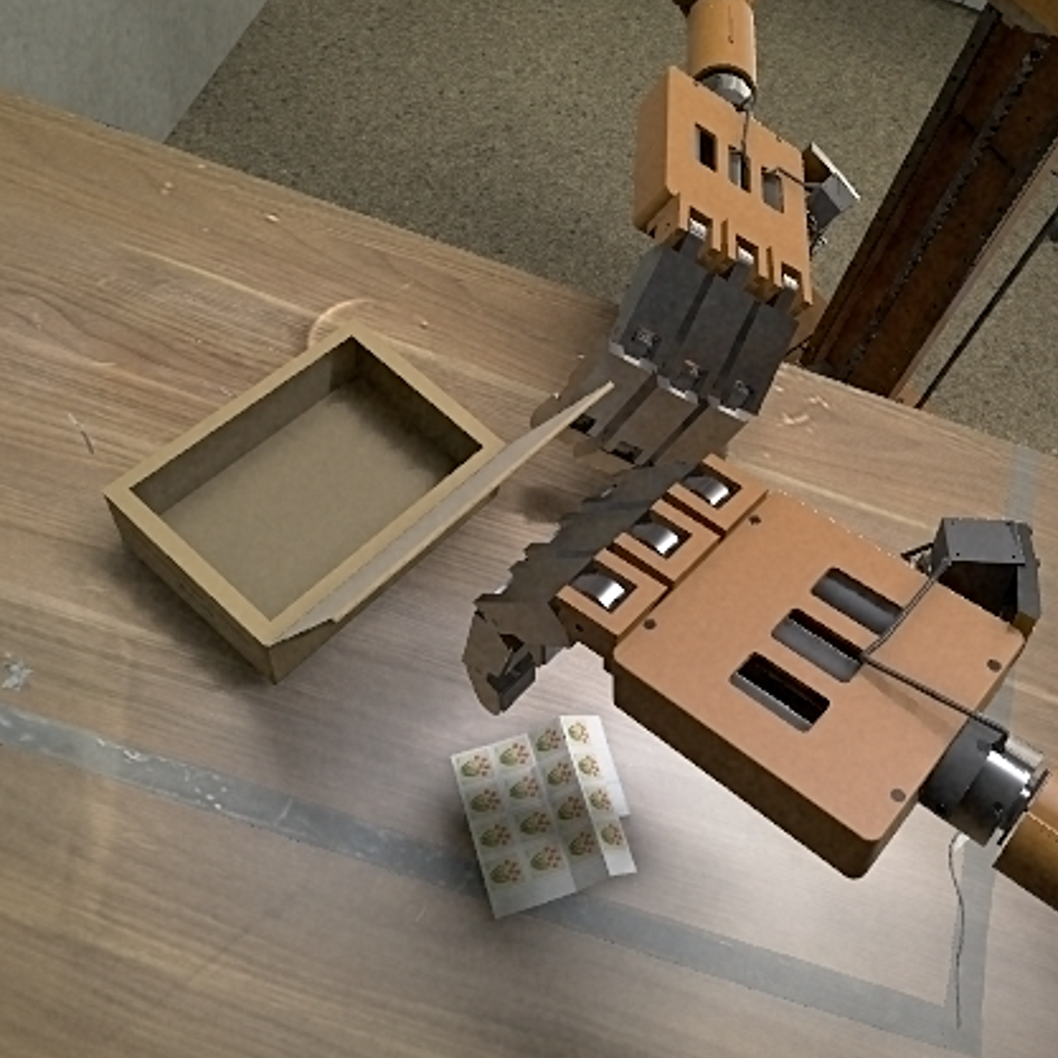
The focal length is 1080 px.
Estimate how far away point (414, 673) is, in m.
0.70
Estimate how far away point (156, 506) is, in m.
0.70
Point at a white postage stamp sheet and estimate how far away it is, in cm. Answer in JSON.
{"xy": [539, 835], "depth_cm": 65.5}
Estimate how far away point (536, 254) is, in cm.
204.4
